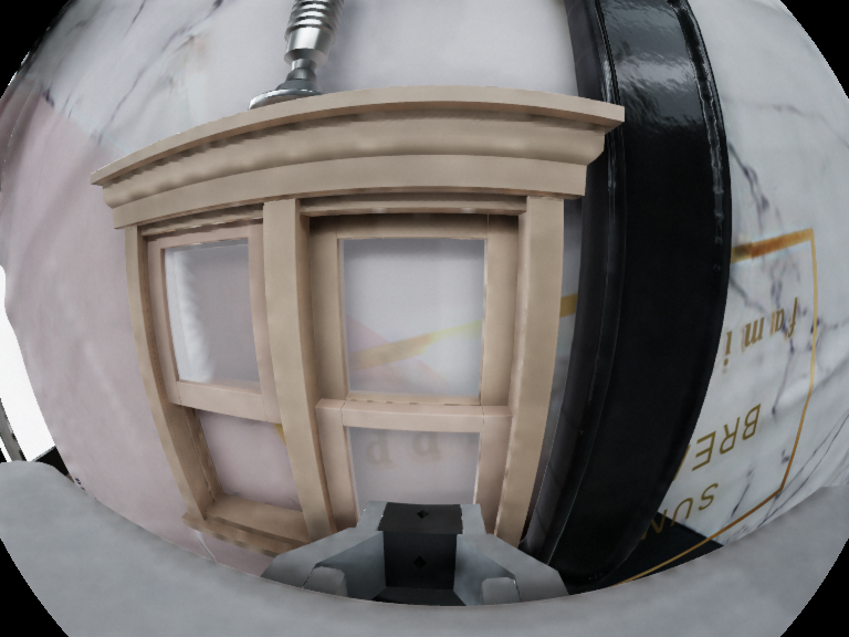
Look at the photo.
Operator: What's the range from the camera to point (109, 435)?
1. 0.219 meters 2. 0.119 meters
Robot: 2.
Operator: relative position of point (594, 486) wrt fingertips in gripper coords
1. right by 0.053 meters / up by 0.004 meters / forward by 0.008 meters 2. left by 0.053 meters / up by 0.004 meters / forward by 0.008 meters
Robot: 1.
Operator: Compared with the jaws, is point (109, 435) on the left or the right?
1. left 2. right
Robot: 1.
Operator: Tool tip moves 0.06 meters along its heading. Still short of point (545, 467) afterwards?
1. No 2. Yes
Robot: 1.
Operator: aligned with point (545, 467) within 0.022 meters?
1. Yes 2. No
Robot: 2.
